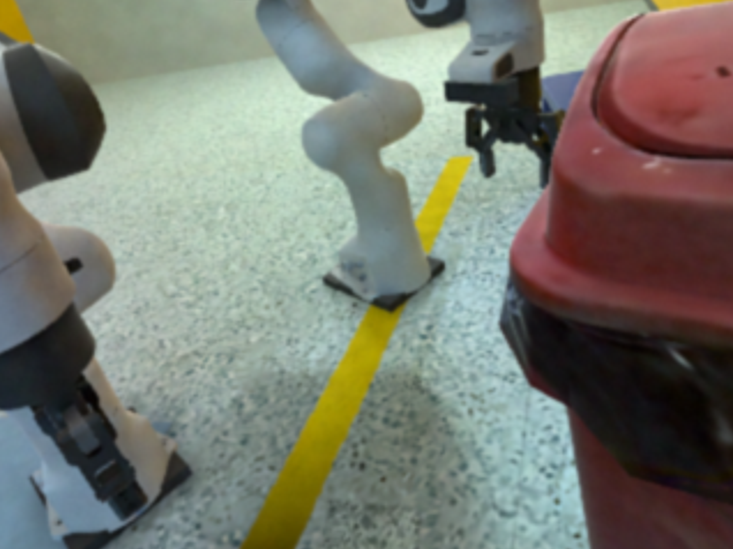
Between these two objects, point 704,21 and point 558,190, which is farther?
point 704,21

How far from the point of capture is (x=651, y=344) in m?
0.276

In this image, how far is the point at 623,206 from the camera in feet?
0.884

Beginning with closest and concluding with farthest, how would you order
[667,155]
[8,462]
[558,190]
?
[667,155] < [558,190] < [8,462]

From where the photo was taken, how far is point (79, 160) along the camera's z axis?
1.354ft

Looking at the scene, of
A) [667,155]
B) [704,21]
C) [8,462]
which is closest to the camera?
[667,155]

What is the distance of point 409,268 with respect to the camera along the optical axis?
108.3 cm

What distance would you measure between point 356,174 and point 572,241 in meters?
0.688

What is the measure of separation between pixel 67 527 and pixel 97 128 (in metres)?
0.605

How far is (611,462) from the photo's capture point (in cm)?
37.0

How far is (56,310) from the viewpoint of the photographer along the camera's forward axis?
35.4cm

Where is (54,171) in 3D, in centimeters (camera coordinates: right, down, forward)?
(-23.1, -7.7, 40.8)

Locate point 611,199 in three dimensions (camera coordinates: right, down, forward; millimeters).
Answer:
(122, -38, 272)

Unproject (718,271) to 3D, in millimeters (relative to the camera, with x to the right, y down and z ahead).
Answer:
(164, -3, 257)

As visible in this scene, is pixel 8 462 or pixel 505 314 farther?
pixel 8 462

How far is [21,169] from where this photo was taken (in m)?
0.388

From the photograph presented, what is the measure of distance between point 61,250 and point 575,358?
59.0cm

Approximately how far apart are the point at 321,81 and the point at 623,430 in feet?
2.641

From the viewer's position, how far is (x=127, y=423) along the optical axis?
0.785 m

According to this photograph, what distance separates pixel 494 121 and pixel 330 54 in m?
0.362

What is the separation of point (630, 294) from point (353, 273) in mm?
894

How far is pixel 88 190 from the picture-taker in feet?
7.071
